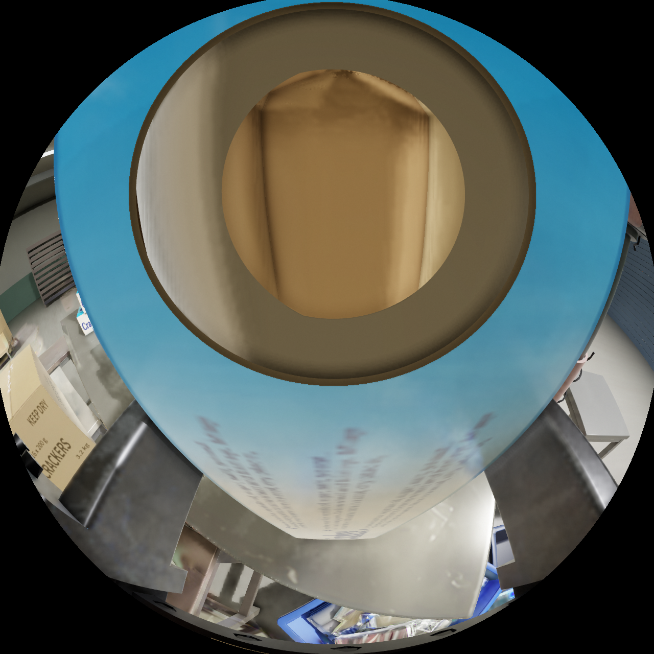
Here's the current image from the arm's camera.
From the camera's point of view, which is nearer: the surface at (456, 529) or the surface at (273, 179)?
The surface at (273, 179).
The surface at (456, 529) from the surface at (273, 179), distance in cm?
26.2 centimetres.
Is the surface at (365, 545) nearer to the camera than the surface at (200, 483), or the other way round?
The surface at (365, 545).
Is the surface at (259, 179) farther from the camera than the surface at (278, 526)?
No.
Given 20 centimetres, is the surface at (342, 275) nearer the camera than that?
Yes.
